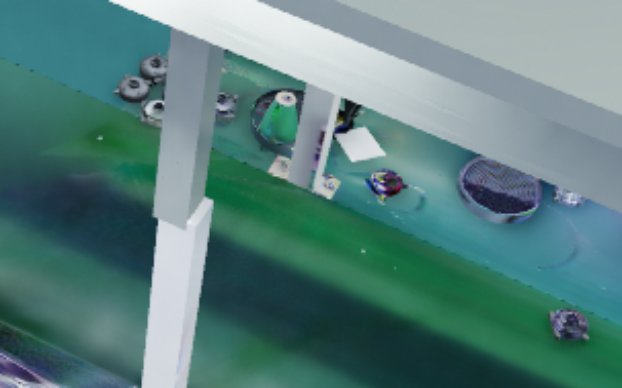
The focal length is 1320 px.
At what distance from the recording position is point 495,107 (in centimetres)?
98.8

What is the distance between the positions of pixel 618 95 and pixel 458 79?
0.10 metres

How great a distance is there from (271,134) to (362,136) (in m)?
0.16

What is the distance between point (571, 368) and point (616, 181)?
95.4 cm

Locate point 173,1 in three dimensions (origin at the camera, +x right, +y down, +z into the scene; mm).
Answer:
(-109, -153, 1049)

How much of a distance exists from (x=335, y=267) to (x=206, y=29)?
3.068 ft

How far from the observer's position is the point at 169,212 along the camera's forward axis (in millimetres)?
1409

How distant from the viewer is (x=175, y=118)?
130.7 centimetres

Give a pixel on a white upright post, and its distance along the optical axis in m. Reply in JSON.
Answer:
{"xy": [313, 163], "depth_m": 2.001}

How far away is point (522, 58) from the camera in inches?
32.96

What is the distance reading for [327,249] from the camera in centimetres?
197.3

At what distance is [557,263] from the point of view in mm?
2024

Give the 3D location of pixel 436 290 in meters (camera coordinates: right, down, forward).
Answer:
(0.184, 0.142, 1.953)

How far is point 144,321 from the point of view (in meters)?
1.83

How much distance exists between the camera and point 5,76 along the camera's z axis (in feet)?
6.92
